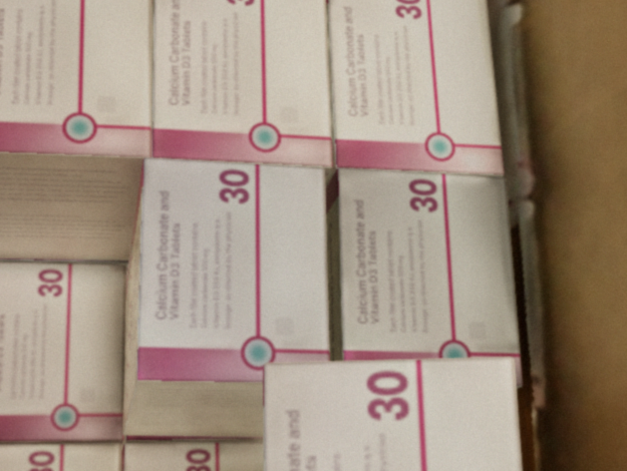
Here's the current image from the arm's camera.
Say which is more distant from the camera: point (500, 54) or the medicine box at pixel (197, 231).
[a] the medicine box at pixel (197, 231)
[b] point (500, 54)
[b]
Say which is more distant from the camera: point (17, 428) or point (107, 13).
[a] point (107, 13)
[b] point (17, 428)
[b]
Say which is more distant from the camera: point (622, 469) or point (190, 146).
[a] point (190, 146)
[b] point (622, 469)
[a]
For this image, determine the depth of point (217, 100).
[a] 934 millimeters
[b] 302 millimeters
[c] 531 millimeters
[d] 1643 millimeters
[b]
Give me the range from the camera to point (212, 101).
[a] 137 millimeters
[b] 302 millimeters
[c] 63 millimeters
[d] 28 millimeters
[b]
